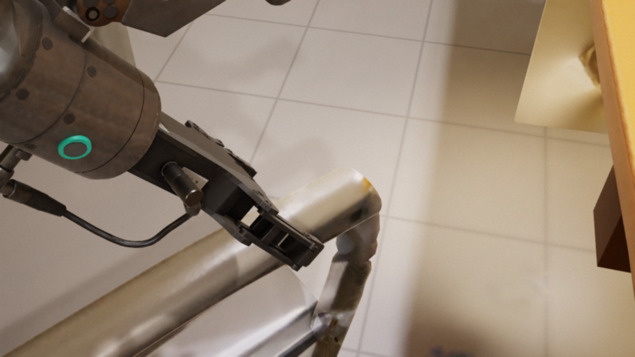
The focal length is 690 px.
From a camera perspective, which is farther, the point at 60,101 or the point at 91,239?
the point at 91,239

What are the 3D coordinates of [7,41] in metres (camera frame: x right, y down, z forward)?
(-0.112, -0.050, 0.248)

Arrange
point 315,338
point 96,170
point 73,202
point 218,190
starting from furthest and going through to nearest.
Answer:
point 73,202 > point 315,338 > point 218,190 > point 96,170

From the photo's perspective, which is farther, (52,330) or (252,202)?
(52,330)

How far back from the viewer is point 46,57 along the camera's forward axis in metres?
0.260

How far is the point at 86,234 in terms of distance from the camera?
0.718 metres

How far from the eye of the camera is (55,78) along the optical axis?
0.867 ft

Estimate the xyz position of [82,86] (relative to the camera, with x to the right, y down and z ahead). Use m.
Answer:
(-0.094, -0.037, 0.275)

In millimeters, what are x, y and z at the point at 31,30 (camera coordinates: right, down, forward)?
(-106, -55, 254)

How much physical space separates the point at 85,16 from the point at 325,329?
41.6 cm

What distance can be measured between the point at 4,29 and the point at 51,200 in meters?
0.103

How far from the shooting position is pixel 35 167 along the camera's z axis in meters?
0.788

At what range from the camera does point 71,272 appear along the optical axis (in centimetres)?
68.3

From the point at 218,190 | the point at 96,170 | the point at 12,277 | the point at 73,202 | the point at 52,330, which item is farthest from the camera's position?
the point at 73,202

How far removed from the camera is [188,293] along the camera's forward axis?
422 millimetres

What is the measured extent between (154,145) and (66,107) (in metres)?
0.056

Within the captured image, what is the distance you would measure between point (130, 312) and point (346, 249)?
0.659 ft

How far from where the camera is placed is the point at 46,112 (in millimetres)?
268

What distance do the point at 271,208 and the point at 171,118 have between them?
7.3 centimetres

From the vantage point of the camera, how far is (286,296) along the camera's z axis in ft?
2.161

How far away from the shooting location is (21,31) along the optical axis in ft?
0.821

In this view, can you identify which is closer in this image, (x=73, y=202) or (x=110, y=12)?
(x=110, y=12)

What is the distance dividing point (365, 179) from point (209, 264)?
12.4cm
